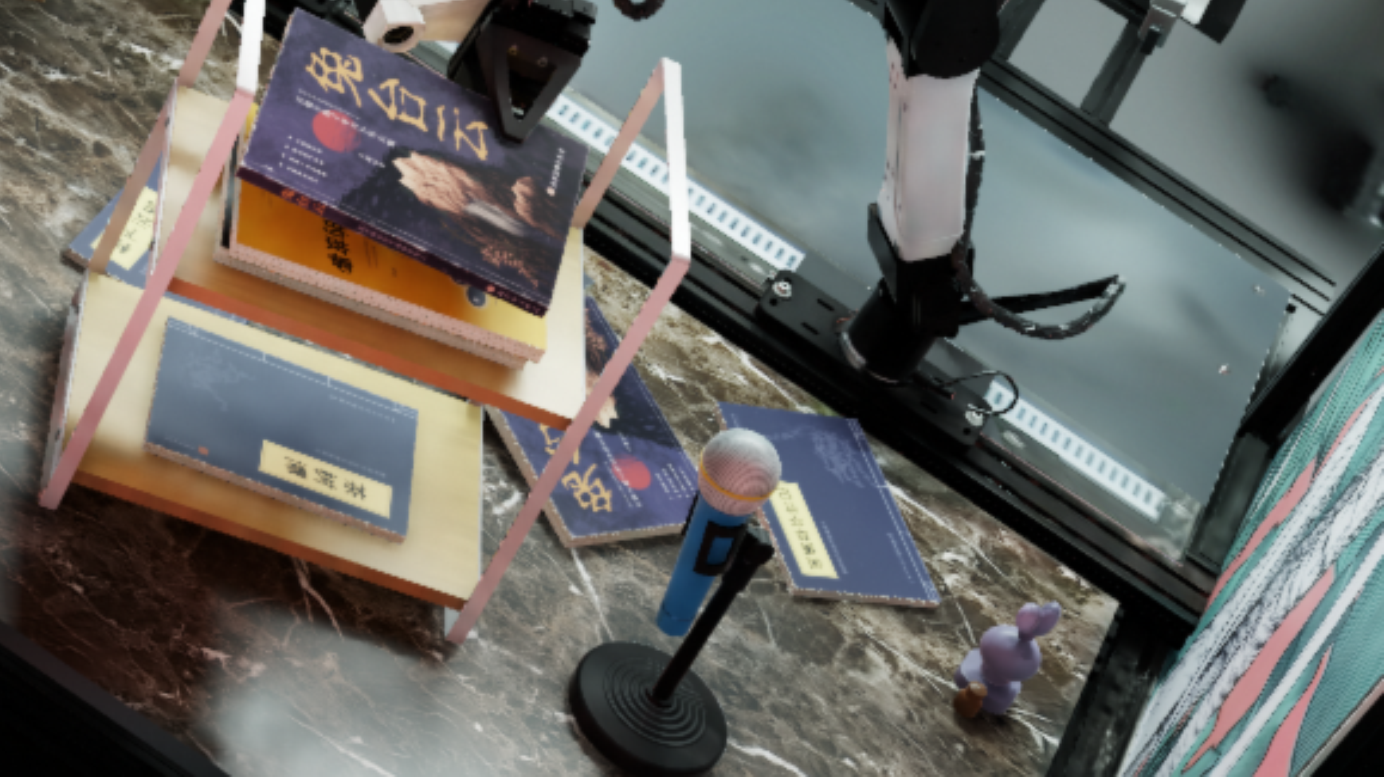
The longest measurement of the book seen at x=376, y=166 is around 0.21 m.
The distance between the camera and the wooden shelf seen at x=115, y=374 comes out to 2.22 m.
